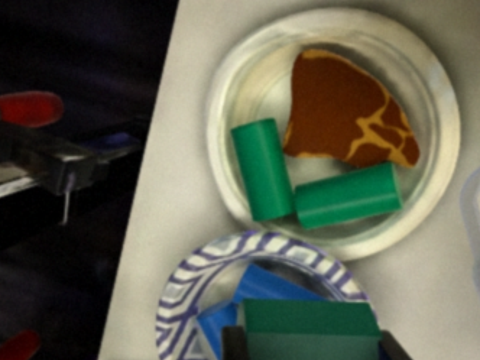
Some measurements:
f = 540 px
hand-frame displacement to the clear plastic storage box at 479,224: Right by 8.3 cm / up by 2.8 cm / forward by 6.1 cm.
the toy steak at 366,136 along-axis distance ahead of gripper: 16.9 cm.
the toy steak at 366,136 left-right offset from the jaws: Right by 6.5 cm.
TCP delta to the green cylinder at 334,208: Right by 4.8 cm / up by 1.5 cm / forward by 16.3 cm.
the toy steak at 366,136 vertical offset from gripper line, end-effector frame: Up by 5.7 cm.
